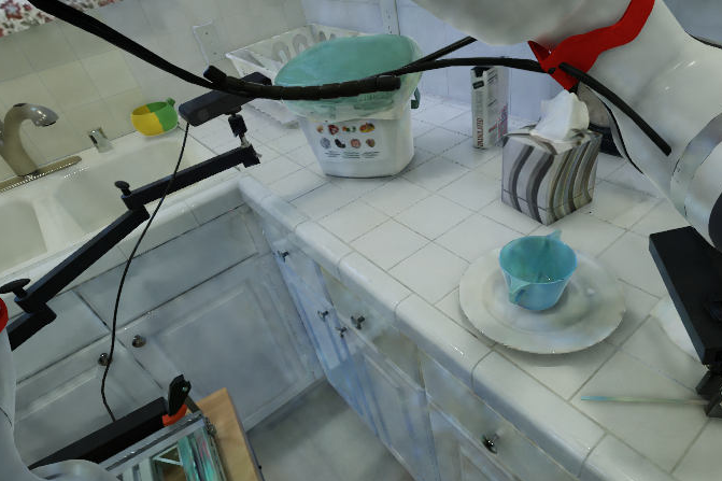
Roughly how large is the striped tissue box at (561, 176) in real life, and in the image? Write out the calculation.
Real size ≈ 15.6 cm
Edges: (502, 167), (595, 181)
Apparent size = sqrt((595 - 502)^2 + (181 - 167)^2) = 94 px
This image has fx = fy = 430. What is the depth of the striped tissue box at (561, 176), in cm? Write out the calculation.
Distance from the camera = focal length * real size / apparent size = 430 * 15.6 / 94 = 71.4 cm
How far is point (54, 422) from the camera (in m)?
1.009
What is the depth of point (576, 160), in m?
0.668
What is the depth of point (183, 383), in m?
0.607
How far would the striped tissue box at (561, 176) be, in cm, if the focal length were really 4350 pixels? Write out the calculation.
Distance from the camera = focal length * real size / apparent size = 4350 * 15.6 / 94 = 721.9 cm
